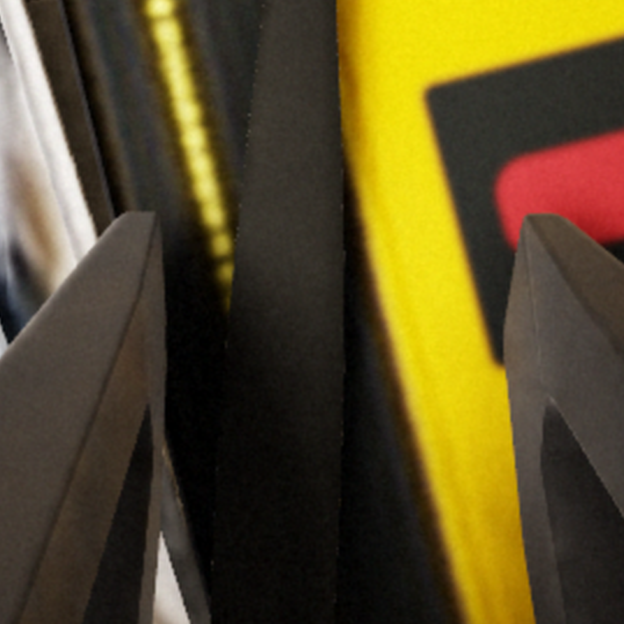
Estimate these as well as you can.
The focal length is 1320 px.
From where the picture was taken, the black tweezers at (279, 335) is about 105 mm away.
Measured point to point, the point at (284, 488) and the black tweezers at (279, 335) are 12 mm apart.
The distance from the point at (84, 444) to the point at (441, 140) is 57 mm.
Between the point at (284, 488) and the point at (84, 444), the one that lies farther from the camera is the point at (284, 488).
